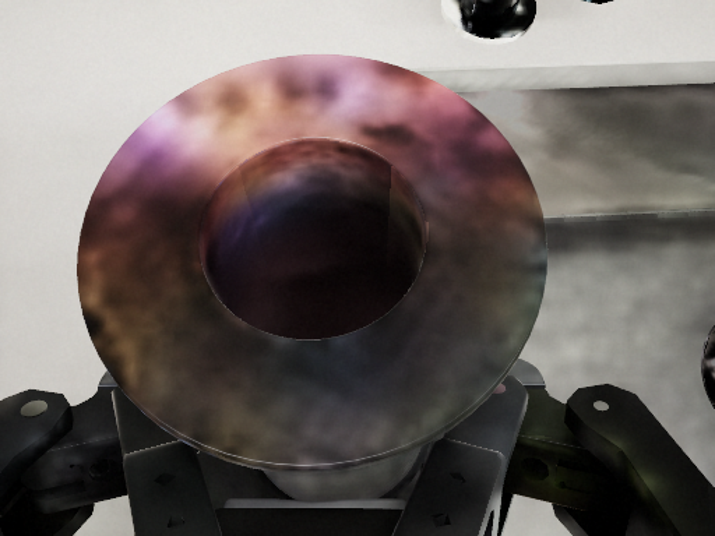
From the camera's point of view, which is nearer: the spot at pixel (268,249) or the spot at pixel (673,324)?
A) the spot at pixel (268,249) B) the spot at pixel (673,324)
A) the spot at pixel (268,249)
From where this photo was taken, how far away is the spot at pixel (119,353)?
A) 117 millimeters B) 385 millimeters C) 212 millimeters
A) 117 millimeters
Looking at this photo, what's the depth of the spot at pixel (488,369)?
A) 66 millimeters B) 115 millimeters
B) 115 millimeters
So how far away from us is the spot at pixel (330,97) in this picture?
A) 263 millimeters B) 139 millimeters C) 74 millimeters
B) 139 millimeters
